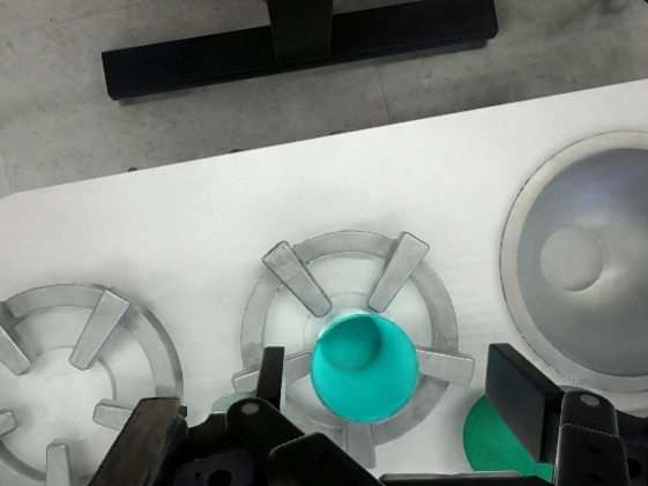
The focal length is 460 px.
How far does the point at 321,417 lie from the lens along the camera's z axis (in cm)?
28.1

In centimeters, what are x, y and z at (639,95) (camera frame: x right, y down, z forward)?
(20.0, -9.4, 29.3)

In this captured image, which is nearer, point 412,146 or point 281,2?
point 412,146

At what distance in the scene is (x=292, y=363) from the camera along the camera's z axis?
0.258 m

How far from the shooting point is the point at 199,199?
0.282 metres

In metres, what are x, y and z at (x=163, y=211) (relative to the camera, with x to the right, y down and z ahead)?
(-0.098, -0.019, 0.281)

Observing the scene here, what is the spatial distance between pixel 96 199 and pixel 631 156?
34.1cm

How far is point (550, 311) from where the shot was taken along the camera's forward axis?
13.37 inches

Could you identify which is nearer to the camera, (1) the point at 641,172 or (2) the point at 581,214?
(1) the point at 641,172

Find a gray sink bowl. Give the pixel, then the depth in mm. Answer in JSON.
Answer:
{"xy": [616, 233], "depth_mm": 347}

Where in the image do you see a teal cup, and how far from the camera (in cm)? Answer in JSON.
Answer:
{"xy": [381, 379], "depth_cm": 24.0}

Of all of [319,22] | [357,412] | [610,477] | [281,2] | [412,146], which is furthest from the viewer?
[319,22]

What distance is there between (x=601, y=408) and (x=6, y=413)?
287mm

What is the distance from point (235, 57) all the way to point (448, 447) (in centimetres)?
62.0

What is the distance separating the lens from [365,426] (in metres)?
0.258

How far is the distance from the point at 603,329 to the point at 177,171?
316 millimetres

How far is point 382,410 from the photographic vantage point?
210 mm

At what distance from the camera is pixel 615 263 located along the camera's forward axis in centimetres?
35.0

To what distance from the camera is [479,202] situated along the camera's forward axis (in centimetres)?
28.8
